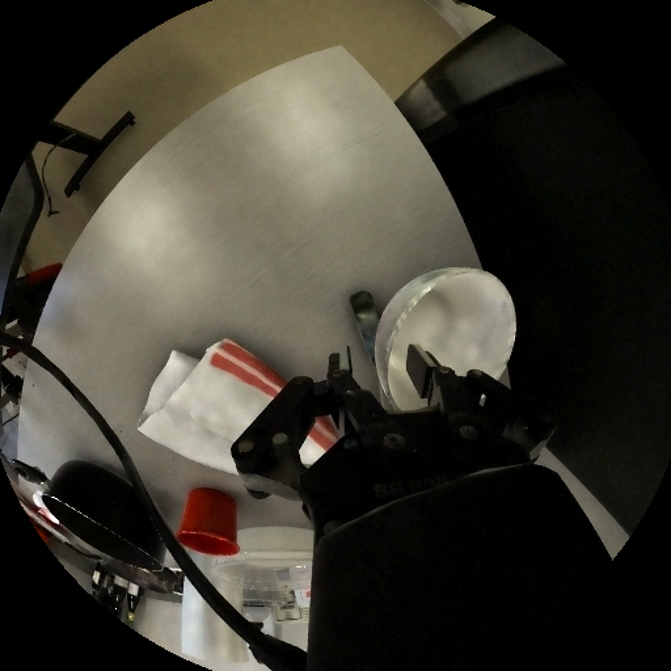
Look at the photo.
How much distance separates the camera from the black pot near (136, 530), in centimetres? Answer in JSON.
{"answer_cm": 18.7}
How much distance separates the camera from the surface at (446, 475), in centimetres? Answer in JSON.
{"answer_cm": 6.2}
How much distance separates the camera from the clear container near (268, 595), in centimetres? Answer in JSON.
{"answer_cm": 32.2}
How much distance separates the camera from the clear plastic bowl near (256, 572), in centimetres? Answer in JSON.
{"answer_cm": 35.3}
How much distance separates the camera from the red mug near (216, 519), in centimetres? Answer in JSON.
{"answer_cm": 22.8}
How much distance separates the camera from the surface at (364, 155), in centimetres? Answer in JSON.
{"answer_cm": 17.1}
